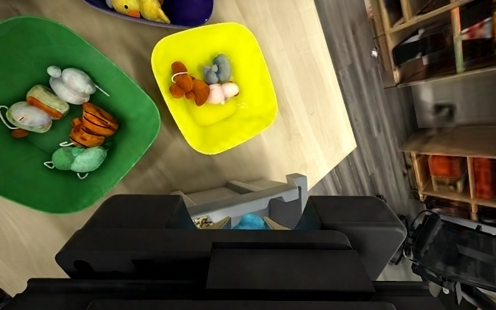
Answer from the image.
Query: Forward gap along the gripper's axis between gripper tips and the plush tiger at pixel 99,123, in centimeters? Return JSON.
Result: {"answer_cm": 16.6}
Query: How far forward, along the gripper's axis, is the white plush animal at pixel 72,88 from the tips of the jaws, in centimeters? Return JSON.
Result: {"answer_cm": 17.9}
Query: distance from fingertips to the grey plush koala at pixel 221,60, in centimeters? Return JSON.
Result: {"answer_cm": 30.8}
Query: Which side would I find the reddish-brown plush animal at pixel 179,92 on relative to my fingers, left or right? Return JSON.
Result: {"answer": "left"}
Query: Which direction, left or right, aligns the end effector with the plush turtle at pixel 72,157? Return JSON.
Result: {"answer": "left"}
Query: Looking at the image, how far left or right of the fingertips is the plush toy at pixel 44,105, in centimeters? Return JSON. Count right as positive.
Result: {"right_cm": -27.3}
